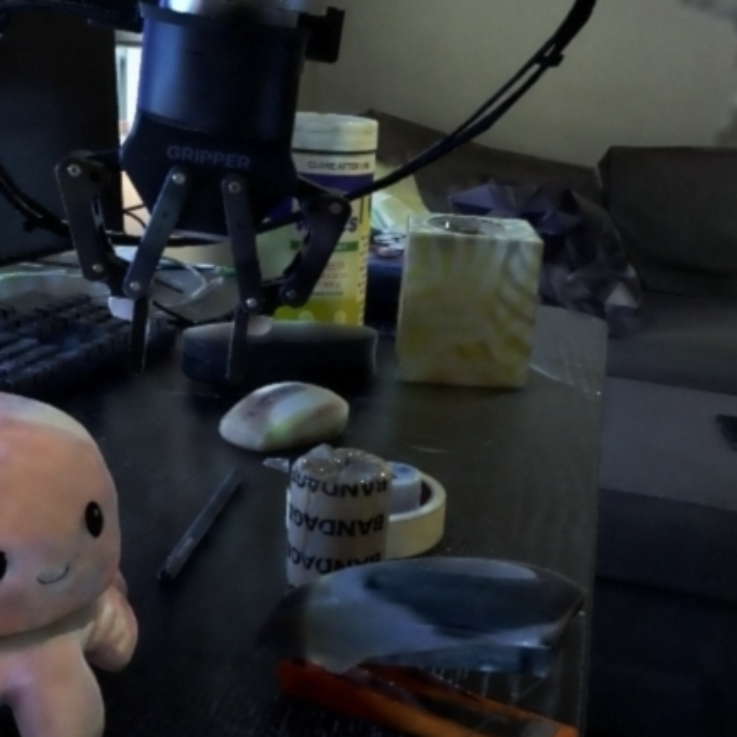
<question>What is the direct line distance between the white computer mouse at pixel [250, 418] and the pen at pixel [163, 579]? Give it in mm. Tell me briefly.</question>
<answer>Looks like 220 mm.</answer>
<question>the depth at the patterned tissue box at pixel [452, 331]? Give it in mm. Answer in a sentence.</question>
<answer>I'd estimate 955 mm.</answer>
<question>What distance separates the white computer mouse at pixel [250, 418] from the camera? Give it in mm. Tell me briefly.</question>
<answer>Close to 788 mm.</answer>
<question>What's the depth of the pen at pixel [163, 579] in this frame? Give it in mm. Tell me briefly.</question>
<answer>Looks like 582 mm.</answer>
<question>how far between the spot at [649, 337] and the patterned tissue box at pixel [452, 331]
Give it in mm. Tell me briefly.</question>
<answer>Roughly 1443 mm.</answer>
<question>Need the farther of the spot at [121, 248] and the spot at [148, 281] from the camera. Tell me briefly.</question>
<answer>Probably the spot at [121, 248].</answer>
